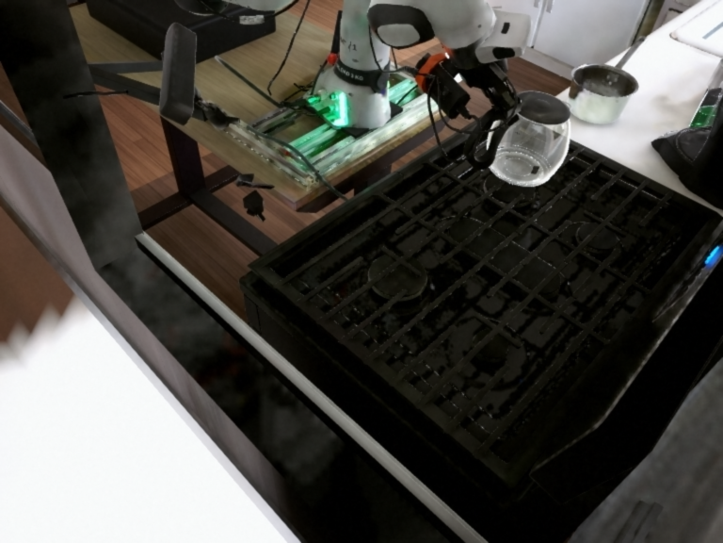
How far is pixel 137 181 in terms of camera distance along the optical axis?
8.274 feet

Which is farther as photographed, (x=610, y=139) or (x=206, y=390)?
(x=610, y=139)

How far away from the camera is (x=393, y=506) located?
733 millimetres

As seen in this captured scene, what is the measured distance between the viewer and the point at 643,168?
1245 mm

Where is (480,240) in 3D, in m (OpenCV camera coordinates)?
(0.224, -0.058, 1.066)

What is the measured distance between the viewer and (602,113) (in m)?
1.322

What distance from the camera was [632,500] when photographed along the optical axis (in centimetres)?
100.9

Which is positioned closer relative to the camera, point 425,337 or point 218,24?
point 425,337

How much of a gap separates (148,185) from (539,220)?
74.83 inches

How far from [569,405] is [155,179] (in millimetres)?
2198

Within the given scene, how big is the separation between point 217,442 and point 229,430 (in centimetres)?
20.8

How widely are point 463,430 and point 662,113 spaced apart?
41.66 inches

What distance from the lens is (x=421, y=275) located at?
3.285ft

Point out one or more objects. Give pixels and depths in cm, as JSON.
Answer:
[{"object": "glass coffee carafe", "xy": [521, 162], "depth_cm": 104.9}, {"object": "stove grate", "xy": [676, 270], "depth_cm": 99.6}, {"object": "silver pot", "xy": [595, 105], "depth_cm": 131.0}]

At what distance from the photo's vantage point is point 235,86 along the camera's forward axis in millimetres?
1496

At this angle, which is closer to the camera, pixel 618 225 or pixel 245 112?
pixel 618 225

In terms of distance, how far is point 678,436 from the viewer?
3.407 ft

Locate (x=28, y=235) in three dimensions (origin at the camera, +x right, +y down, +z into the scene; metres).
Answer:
(-1.279, -0.139, 2.179)
